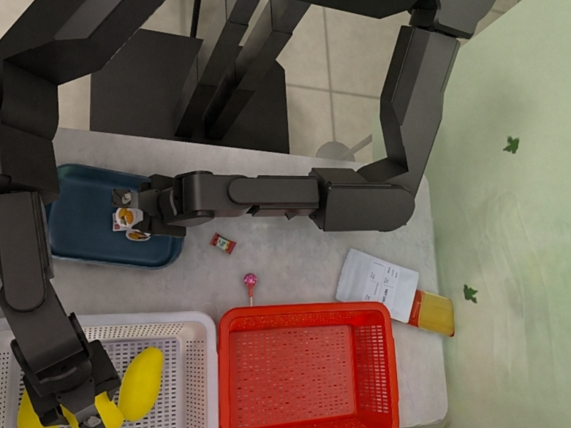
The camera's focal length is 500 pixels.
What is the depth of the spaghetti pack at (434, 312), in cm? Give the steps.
Real size ≈ 8.5 cm
Opposite edges: (429, 330), (439, 295)
Size in pixels = sqrt((439 - 429)^2 + (330 - 295)^2) = 36 px
Depth = focal length * real size / size in pixels = 500 * 8.5 / 36 = 118.1 cm
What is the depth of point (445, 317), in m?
1.17
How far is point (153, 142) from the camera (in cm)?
99.4
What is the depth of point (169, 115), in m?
1.53
